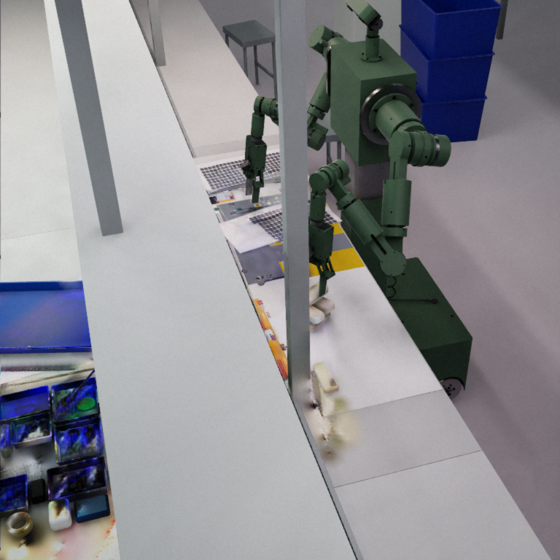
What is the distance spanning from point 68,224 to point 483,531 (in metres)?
1.783

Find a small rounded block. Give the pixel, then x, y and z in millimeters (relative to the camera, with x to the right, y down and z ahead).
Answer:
[58,516], at (-501, 536, 1802)

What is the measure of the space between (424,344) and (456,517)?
1136 millimetres

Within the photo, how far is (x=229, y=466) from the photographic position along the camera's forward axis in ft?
3.835

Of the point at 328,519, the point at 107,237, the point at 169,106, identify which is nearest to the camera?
the point at 328,519

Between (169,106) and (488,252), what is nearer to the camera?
(169,106)

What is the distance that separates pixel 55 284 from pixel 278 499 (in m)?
1.598

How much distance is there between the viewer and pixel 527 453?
289.6cm

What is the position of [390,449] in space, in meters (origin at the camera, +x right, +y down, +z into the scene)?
(0.274, 0.420, 1.972)

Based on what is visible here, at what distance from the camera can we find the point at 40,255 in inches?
106.04

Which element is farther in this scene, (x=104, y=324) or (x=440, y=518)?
(x=440, y=518)

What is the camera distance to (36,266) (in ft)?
8.673

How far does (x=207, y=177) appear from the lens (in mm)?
3045

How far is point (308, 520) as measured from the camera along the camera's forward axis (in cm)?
108.9

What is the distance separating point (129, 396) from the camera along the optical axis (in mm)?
1290

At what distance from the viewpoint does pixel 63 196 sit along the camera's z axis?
2999 mm

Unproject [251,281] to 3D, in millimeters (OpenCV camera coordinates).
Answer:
(-90, 3, 2538)

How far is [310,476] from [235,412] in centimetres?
17.3
